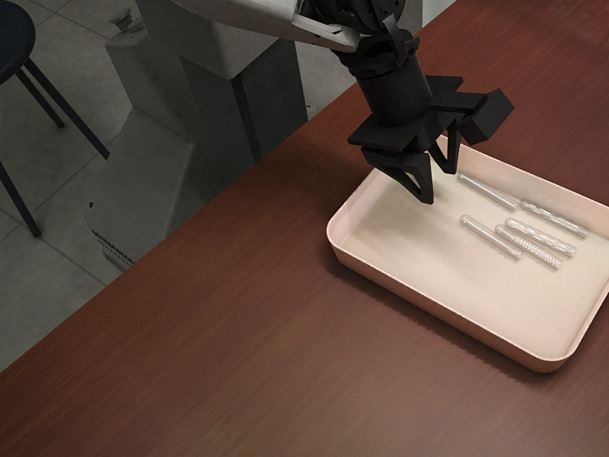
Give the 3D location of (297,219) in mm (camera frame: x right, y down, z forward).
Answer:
(-8, -9, 758)

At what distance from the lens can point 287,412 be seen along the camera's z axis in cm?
63.5

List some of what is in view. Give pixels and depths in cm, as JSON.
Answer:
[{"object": "clear glass test tube", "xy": [540, 252], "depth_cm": 67.7}, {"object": "stool", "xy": [15, 33], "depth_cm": 147.9}]

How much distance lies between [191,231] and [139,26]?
48.8 centimetres

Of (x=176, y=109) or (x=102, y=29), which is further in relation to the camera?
(x=102, y=29)

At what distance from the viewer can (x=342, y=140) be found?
2.674 feet

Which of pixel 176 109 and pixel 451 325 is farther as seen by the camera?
pixel 176 109

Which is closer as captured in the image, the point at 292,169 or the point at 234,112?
the point at 292,169

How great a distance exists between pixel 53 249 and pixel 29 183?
0.819 feet

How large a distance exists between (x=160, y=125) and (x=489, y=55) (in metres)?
0.61

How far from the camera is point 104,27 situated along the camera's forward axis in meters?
2.20

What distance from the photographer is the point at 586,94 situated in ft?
2.65

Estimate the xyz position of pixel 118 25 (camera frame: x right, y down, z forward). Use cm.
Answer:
(-30.7, -33.4, 113.0)

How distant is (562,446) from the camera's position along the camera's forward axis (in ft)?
1.93

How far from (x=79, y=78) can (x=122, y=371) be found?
1.59 m

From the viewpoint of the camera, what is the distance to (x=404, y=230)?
0.73 metres

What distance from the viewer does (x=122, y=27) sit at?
1133 mm

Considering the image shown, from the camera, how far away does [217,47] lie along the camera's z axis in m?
0.81
